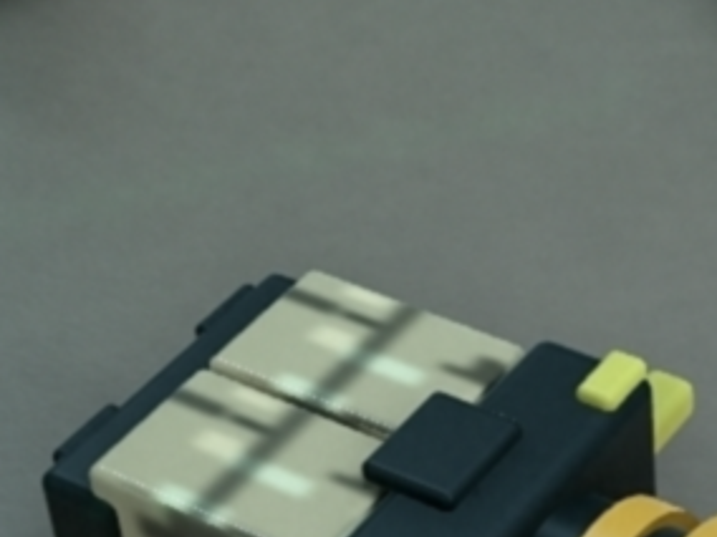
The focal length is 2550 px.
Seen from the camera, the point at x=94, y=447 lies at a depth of 24.0 centimeters.
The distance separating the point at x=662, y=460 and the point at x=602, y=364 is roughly 4.1 centimeters.
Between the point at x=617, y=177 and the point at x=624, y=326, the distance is 2.7 centimeters.
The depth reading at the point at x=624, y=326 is 28.9 centimeters.
